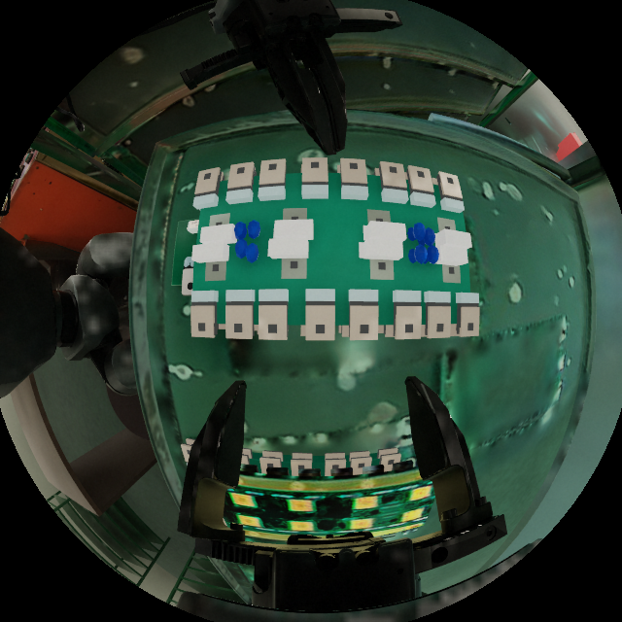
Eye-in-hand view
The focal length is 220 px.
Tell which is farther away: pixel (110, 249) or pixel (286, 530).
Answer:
Looks like pixel (110, 249).
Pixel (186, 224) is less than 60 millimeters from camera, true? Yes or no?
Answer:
No
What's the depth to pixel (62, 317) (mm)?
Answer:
The depth is 182 millimeters.
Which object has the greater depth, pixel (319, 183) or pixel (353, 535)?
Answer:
That's pixel (319, 183).
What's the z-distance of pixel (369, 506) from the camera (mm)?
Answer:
The depth is 118 millimeters.
